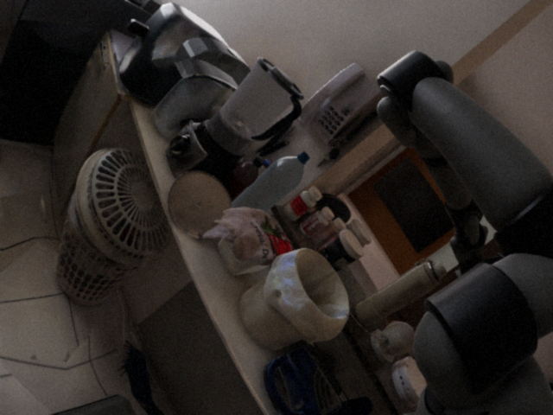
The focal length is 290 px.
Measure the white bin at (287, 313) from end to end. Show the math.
Actual size ≈ 26.1 cm
Opposite edges: (239, 308), (345, 288)
Size in the image = sqrt((345 - 239)^2 + (308 - 288)^2) = 108 px
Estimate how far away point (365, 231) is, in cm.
88.6
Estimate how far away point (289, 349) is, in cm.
62.7
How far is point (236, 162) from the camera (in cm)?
82.0
